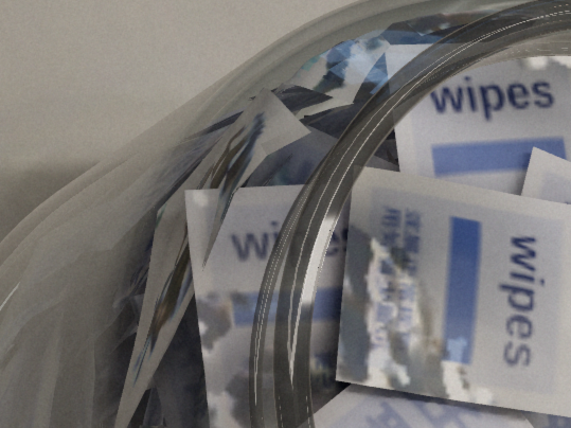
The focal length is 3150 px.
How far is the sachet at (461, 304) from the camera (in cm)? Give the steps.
True span ≈ 5.2 cm
Edges: (447, 399), (479, 187)
Span in pixels = √((479 − 447)² + (399 − 187)²) = 214 px
Depth = focal length × true span / span in pixels = 3150 × 5.2 / 214 = 76.5 cm
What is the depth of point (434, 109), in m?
0.746
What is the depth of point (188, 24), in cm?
93.6
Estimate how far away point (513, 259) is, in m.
0.731
